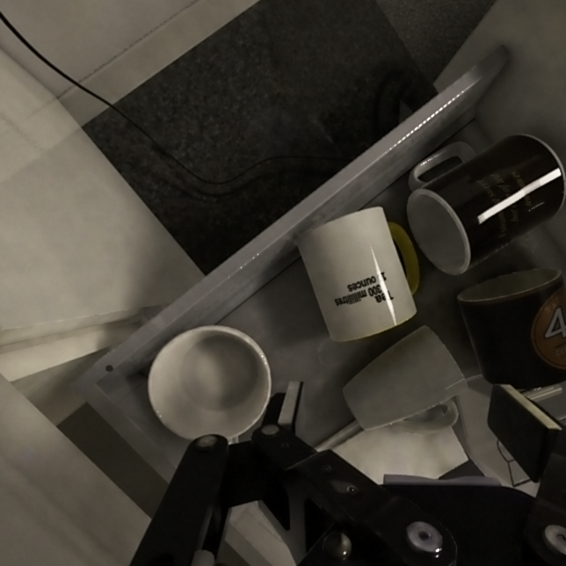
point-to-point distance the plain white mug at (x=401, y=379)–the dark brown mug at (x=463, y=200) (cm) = 15.7
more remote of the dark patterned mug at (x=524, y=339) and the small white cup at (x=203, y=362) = small white cup
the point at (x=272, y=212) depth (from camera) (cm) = 103.6
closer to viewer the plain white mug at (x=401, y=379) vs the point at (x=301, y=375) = plain white mug at (x=401, y=379)
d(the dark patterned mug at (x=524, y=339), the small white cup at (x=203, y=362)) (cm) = 29.3
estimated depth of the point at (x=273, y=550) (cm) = 27.7
